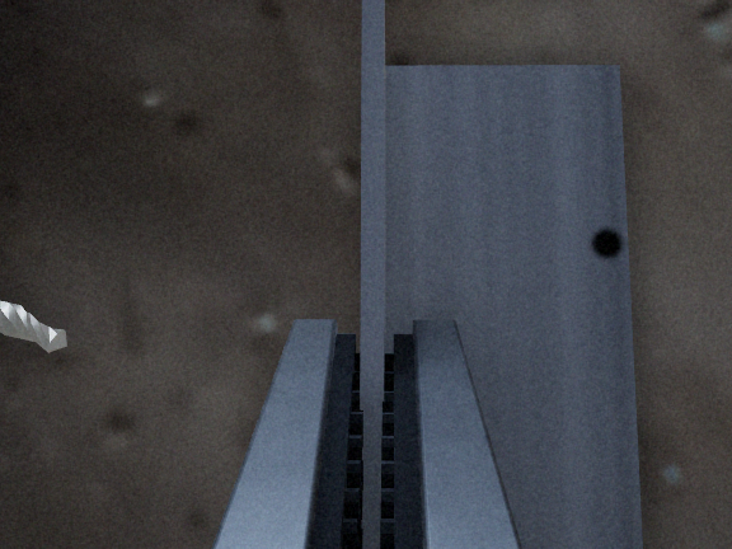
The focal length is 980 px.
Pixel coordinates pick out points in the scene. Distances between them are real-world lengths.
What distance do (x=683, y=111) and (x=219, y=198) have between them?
0.072 meters

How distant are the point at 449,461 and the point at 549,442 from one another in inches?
1.82

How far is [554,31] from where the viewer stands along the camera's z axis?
0.497ft

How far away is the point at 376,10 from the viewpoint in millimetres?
97

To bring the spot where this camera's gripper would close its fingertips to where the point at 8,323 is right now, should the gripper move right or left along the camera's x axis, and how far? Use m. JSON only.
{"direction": "left", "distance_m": 0.043}

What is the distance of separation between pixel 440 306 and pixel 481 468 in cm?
4.9

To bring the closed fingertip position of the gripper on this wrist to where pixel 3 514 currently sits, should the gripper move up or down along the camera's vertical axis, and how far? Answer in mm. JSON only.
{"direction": "down", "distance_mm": 18}

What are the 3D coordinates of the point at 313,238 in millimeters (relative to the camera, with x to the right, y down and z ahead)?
(-8, -5, 147)

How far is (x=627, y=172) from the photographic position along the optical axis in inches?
5.78

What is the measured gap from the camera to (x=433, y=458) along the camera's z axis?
0.076m

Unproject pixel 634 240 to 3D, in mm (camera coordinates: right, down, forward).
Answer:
(40, -5, 145)

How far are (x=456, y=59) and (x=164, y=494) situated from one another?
0.078 m

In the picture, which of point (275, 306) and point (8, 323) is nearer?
point (8, 323)

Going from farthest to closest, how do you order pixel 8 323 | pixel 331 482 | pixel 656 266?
pixel 656 266 → pixel 8 323 → pixel 331 482

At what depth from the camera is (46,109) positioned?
5.98 inches

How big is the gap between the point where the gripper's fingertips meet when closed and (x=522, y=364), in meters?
0.027

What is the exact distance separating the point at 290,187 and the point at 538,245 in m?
0.043

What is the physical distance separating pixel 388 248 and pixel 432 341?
0.030 m

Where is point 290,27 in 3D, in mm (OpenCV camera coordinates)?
(-12, -39, 153)

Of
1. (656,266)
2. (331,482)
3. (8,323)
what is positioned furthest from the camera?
(656,266)

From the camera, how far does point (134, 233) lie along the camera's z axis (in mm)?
148

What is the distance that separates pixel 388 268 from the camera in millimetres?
123

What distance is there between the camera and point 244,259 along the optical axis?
5.76 inches

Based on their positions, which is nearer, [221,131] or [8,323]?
[8,323]

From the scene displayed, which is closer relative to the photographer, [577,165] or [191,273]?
[577,165]

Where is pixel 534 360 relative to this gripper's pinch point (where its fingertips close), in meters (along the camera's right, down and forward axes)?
(0.020, -0.005, 0.019)

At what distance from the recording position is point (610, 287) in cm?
12.2
